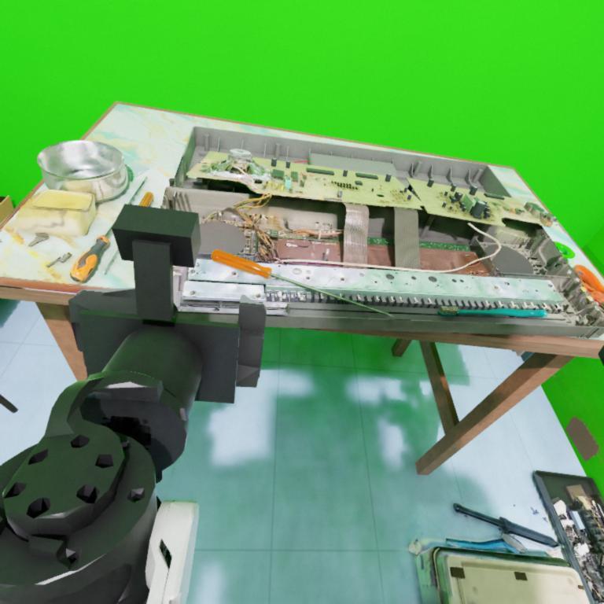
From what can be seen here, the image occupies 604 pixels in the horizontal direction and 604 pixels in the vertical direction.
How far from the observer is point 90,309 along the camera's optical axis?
0.819 ft

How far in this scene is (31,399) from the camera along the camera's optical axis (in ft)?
3.948

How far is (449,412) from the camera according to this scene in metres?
1.109

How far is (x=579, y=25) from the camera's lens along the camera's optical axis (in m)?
0.935

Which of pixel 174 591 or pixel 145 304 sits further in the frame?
pixel 145 304

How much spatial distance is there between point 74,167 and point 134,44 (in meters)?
0.525

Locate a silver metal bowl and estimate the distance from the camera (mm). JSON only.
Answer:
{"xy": [102, 179], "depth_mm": 589}

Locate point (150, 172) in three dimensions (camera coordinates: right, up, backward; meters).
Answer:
(-0.290, 0.248, -0.705)

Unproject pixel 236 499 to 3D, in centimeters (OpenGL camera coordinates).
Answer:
(-19.7, -59.2, -110.4)

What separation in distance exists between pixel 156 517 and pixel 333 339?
145.0cm

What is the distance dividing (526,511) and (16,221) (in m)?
1.572

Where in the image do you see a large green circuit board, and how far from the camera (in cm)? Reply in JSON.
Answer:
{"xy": [356, 182], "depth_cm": 68.5}

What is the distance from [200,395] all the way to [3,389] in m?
1.323

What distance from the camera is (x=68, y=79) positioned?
3.335 feet

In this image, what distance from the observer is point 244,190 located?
0.710 meters

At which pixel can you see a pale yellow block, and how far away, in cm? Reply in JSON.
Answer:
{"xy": [57, 219], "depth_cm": 54.4}

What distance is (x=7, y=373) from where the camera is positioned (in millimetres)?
1248

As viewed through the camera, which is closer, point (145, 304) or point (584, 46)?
point (145, 304)

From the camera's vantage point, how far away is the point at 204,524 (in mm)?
1048
